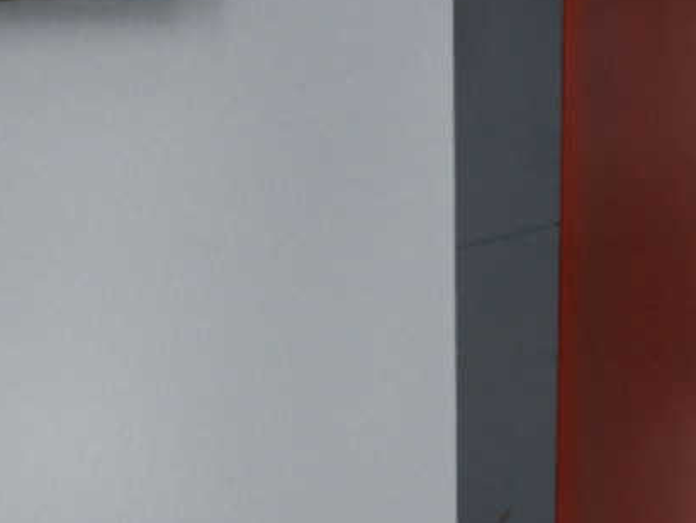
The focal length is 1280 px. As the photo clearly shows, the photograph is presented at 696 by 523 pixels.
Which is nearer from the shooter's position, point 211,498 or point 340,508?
point 211,498

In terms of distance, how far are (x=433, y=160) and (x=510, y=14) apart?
1.56 meters

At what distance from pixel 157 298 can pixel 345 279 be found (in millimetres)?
90

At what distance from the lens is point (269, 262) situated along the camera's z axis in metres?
0.42

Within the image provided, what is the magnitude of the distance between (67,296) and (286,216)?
9.3 cm

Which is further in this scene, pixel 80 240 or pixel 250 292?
pixel 250 292

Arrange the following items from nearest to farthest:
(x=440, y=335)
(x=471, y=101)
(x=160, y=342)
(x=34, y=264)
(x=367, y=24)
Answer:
(x=34, y=264) < (x=160, y=342) < (x=367, y=24) < (x=440, y=335) < (x=471, y=101)

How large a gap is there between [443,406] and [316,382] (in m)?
0.08

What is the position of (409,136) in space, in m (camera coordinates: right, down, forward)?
(0.023, -0.046, 0.476)

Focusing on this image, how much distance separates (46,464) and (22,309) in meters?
0.05

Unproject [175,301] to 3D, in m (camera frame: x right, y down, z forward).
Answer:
(-0.053, 0.012, 0.392)

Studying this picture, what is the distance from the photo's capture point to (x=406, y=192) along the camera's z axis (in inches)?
18.82

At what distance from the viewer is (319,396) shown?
45.2cm

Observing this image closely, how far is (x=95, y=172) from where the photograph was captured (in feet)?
1.19

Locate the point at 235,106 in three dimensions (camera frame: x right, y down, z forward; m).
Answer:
(-0.035, -0.049, 0.402)

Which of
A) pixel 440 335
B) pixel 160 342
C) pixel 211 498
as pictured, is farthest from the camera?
pixel 440 335

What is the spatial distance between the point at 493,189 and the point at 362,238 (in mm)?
1571

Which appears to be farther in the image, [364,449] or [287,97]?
[364,449]

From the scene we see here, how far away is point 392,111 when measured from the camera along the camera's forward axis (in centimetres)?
46.6

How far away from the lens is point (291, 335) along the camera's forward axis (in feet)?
1.43

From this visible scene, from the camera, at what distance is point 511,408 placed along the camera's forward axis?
6.987ft

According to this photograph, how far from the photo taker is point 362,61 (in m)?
0.45

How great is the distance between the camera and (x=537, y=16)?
2.06 metres
